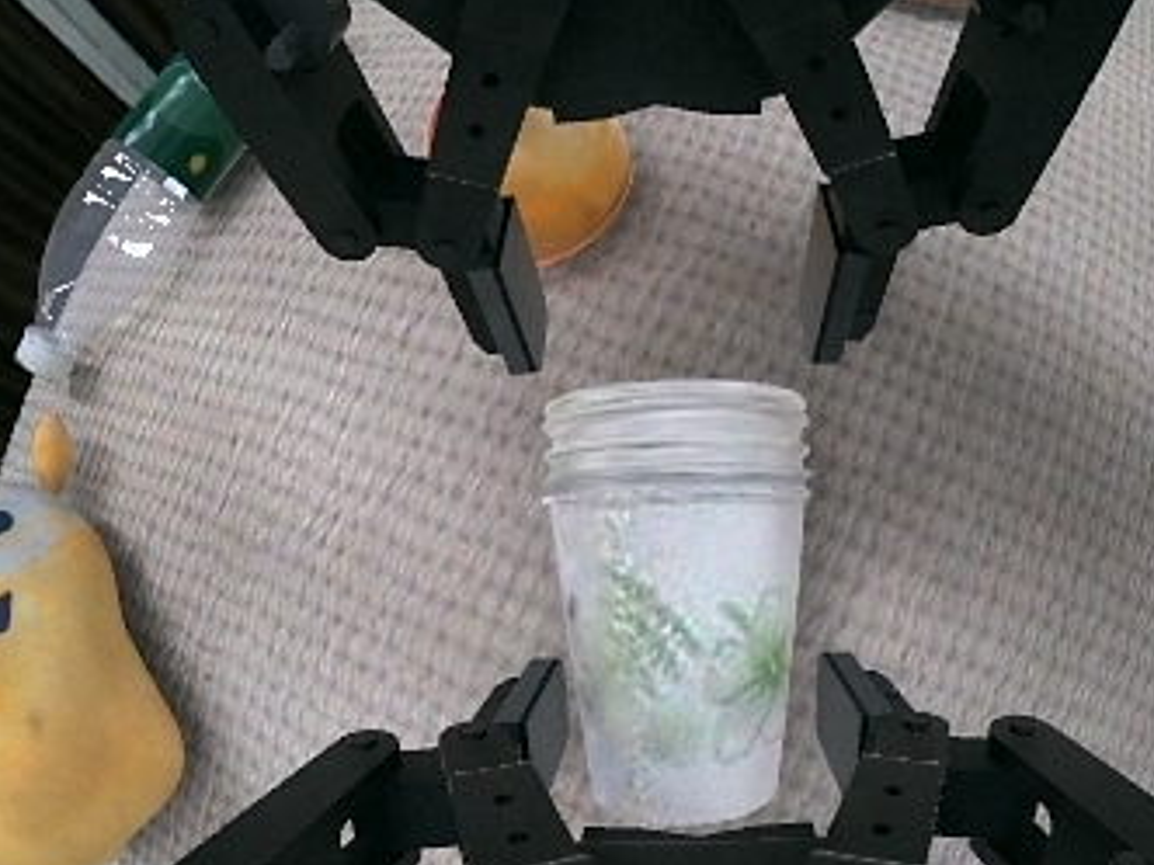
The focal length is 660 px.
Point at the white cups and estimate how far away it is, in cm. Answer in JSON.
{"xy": [686, 658], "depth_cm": 14.5}
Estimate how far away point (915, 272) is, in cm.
22.0
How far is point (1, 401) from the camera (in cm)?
39.3
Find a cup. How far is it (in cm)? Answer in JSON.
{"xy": [731, 446], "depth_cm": 14.4}
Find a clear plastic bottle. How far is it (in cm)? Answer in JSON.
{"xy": [95, 286], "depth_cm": 19.3}
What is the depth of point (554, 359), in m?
0.22
